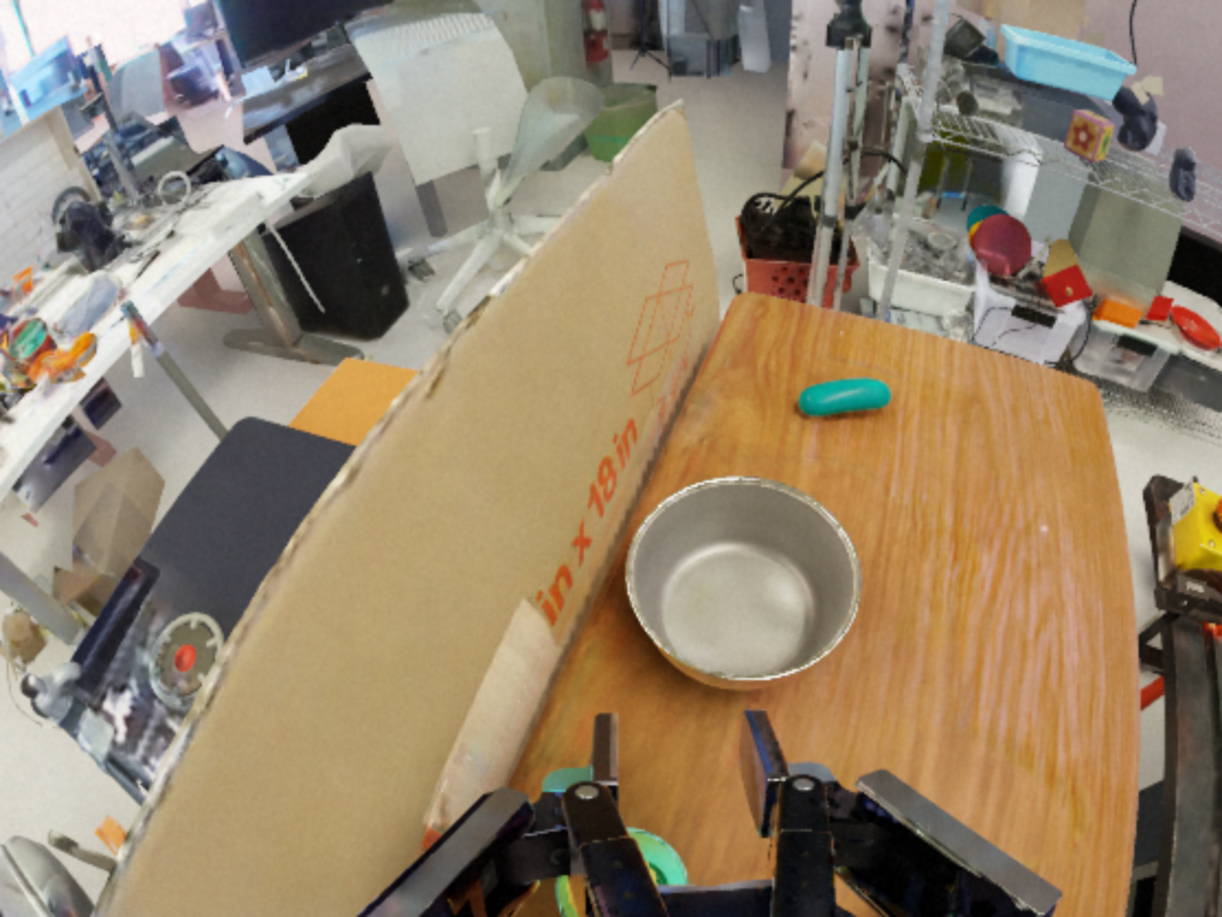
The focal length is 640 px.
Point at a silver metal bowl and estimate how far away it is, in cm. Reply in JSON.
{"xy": [753, 615], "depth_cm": 34.2}
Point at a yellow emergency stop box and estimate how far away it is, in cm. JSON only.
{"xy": [1218, 536], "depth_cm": 33.0}
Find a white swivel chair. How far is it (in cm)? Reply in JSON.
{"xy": [470, 93], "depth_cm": 154.0}
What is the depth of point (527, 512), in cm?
32.6
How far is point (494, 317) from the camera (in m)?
0.280
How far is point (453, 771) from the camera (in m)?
0.278
